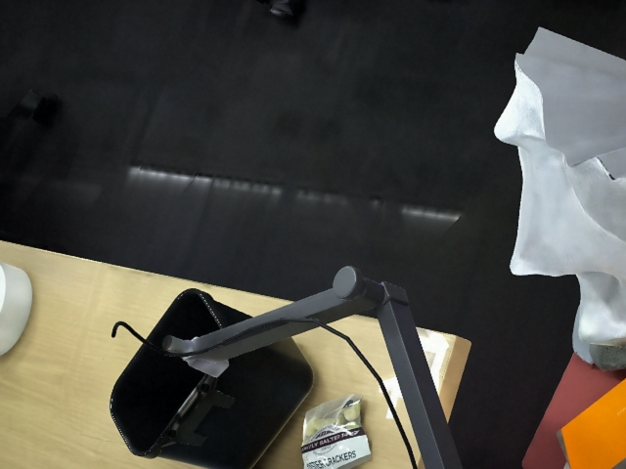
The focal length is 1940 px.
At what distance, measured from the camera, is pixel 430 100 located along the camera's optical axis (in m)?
3.434

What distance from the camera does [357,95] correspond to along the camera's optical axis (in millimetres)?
3588

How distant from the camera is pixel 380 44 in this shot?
3.587 meters

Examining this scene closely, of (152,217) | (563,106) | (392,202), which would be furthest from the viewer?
(152,217)

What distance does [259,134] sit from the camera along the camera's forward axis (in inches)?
148.38

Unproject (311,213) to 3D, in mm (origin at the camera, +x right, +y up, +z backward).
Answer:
(-3, 39, -3574)

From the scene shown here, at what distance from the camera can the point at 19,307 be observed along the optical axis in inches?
108.53

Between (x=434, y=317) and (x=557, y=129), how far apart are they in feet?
4.187

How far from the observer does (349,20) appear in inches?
144.88

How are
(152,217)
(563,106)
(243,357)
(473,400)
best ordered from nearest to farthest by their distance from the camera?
1. (563,106)
2. (243,357)
3. (473,400)
4. (152,217)

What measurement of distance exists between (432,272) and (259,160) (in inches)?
22.97

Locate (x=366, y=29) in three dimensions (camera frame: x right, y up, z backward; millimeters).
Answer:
(100, 383, -3633)

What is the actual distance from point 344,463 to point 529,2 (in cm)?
135.2

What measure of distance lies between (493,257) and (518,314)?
126 millimetres

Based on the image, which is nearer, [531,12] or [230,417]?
[230,417]

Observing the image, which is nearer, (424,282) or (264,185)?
(424,282)

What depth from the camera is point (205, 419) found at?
2213mm

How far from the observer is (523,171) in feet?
6.899

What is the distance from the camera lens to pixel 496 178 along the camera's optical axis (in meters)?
3.249

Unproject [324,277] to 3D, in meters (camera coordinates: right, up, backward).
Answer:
(0.020, -0.076, -3.490)

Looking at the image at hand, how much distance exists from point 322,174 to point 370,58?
0.766 feet

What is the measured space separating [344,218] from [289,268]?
0.502 feet
